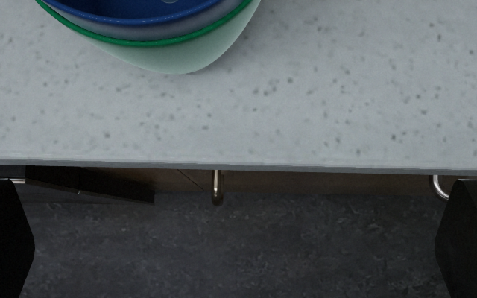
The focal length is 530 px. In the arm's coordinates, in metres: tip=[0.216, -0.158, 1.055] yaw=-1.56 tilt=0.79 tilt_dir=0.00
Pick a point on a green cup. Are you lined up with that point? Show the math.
Green cup: pixel (140, 54)
Going straight down, the gripper lands at: (233, 209)
Error right in the picture ~ -0.027 m
Error up in the picture ~ 0.035 m
Picture right, in the arm's axes = (cos(yaw), sin(yaw)) = (cos(-1.56), sin(-1.56)) = (0.011, -1.000)
Picture up, in the arm's axes = (-sin(yaw), cos(yaw)) = (1.000, 0.011)
Move = error right * picture right + error up * picture up = -0.027 * (0.011, -1.000) + 0.035 * (1.000, 0.011) = (0.035, 0.027) m
Target = tip + move = (0.216, -0.158) + (0.035, 0.027) = (0.251, -0.131) m
Length of the move = sqrt(0.035**2 + 0.027**2) = 0.044 m
Lined up (within 0.02 m)? 0.044 >= 0.02, so no
